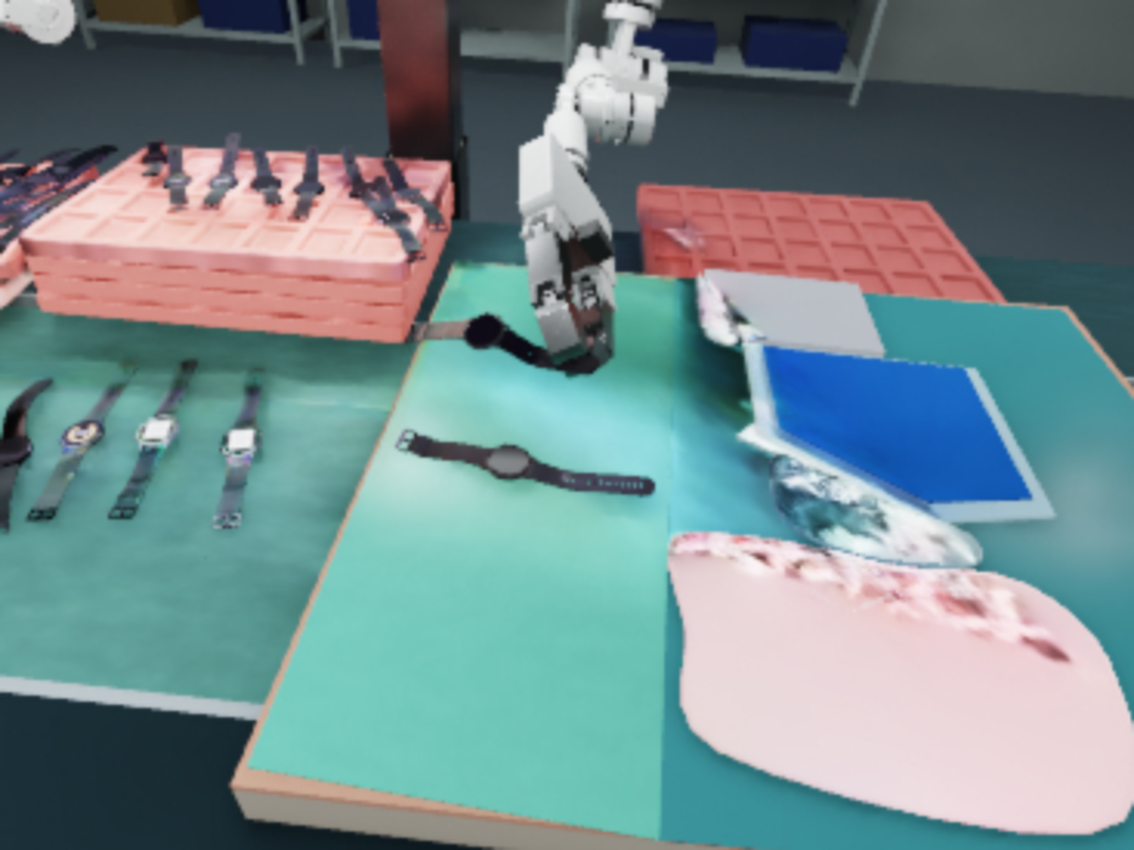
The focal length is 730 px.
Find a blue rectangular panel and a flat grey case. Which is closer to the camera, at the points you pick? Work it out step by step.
Blue rectangular panel: pixel (900, 431), depth ≈ 75.2 cm
Flat grey case: pixel (808, 316), depth ≈ 91.1 cm
Comparison: 75.2 < 91.1
Answer: blue rectangular panel
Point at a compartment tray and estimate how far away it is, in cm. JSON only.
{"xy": [248, 233], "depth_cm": 94.5}
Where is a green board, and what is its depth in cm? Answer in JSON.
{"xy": [545, 653], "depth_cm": 55.6}
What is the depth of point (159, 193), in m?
1.046
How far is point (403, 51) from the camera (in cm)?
128.4
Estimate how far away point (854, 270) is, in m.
1.087
